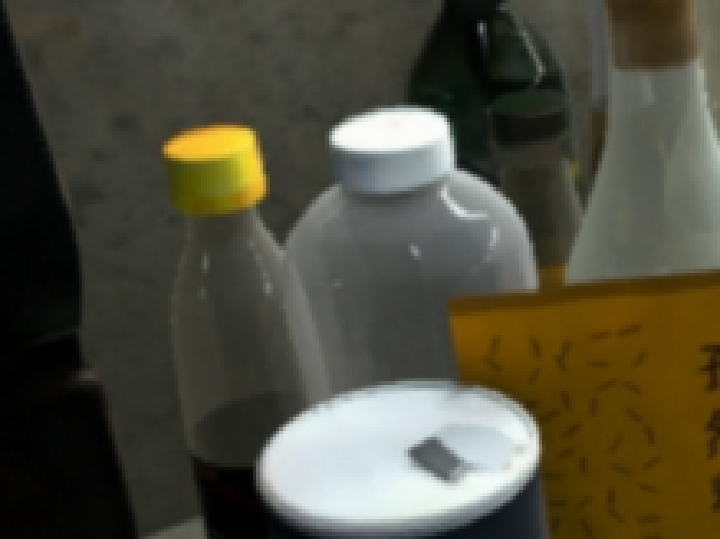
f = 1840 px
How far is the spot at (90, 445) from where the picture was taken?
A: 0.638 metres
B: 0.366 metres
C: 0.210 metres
A
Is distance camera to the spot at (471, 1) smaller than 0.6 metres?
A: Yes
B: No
B
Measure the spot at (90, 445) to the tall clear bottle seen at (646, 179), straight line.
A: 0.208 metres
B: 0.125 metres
A
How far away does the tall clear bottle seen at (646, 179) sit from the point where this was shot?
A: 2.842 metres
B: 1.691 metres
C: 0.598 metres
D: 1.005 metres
C
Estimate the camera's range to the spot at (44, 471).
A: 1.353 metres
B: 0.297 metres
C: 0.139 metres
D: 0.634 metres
D
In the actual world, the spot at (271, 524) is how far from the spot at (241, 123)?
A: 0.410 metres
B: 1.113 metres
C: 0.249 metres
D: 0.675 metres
C
